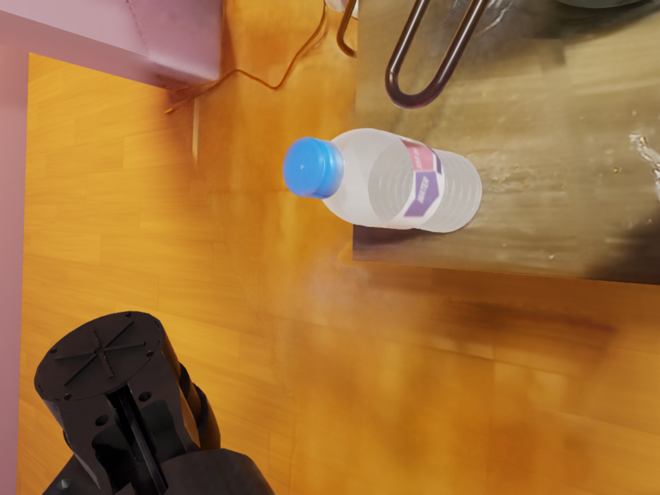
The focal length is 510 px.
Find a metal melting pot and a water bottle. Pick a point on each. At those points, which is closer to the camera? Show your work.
Metal melting pot: at (467, 34), depth ≈ 23.1 cm
Water bottle: at (393, 176), depth ≈ 29.6 cm
Depths: 23.1 < 29.6
Closer to the camera: metal melting pot
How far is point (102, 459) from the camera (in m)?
0.22
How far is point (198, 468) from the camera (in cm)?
17.5
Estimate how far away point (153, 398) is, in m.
0.23
